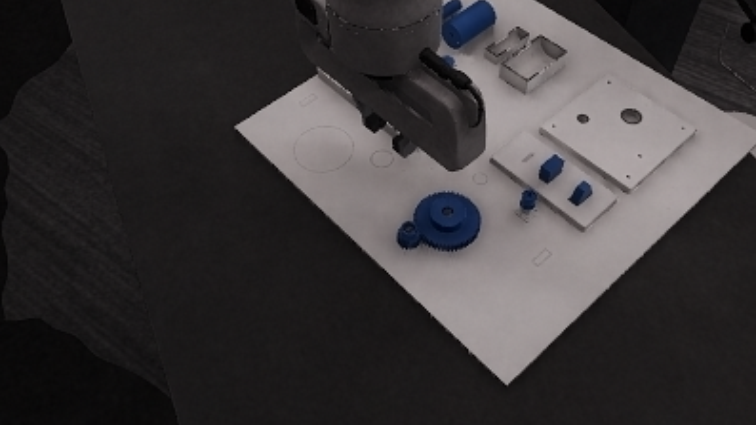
Operator: Quick check: width of the large blue gear at [435, 220], in cm? No need to be exact.
Robot: 6
Operator: I'd like the distance from the camera to the large blue cylinder at [465, 21]. I need it in cm. No need to be exact.
Robot: 79
